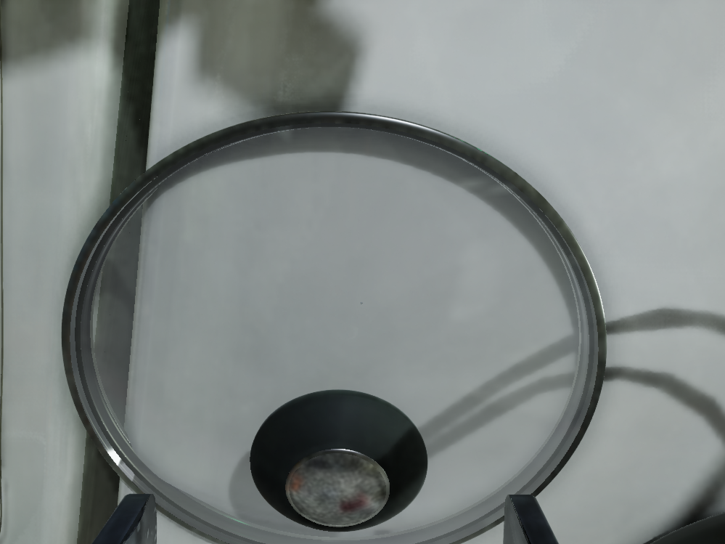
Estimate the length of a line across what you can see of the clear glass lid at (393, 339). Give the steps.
True size ≈ 18.5 cm
Opposite edges: (61, 339), (606, 339)
Apparent size = 606 - 61 = 545 px
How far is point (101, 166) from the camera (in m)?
0.204
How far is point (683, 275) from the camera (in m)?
0.222
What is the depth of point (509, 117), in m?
0.197
